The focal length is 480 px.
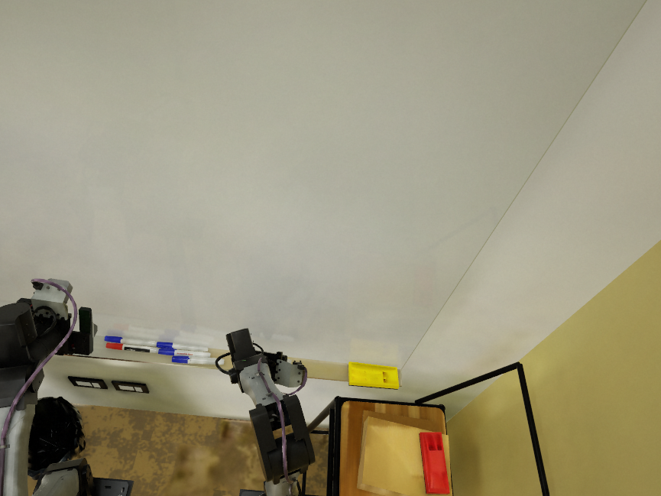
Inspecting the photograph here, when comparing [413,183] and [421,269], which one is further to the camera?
[421,269]

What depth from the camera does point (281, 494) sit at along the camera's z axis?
3.242ft

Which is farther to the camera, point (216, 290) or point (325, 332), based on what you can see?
point (325, 332)

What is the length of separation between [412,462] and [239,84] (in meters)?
1.028

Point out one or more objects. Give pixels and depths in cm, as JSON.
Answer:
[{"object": "yellow board eraser", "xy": [363, 376], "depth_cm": 138.0}, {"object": "red board eraser", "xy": [439, 479], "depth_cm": 121.4}, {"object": "brown cardboard box", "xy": [394, 434], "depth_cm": 128.4}]

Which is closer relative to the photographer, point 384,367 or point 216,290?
point 216,290

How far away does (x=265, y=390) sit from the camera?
3.103 feet

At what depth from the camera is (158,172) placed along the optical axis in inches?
31.91

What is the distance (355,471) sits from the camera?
4.224 feet

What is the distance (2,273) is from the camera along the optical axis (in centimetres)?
111.6

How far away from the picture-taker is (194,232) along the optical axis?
944 millimetres

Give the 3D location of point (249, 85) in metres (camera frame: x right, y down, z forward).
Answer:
(-0.111, -0.222, 0.659)

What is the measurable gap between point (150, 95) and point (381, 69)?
0.327 meters

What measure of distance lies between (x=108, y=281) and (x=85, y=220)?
23.0cm

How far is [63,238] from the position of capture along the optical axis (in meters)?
0.988

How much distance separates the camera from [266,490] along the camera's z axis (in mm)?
1047

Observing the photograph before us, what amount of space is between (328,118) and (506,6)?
0.268 metres

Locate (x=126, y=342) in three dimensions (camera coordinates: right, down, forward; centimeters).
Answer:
(-56.4, 25.9, 135.4)
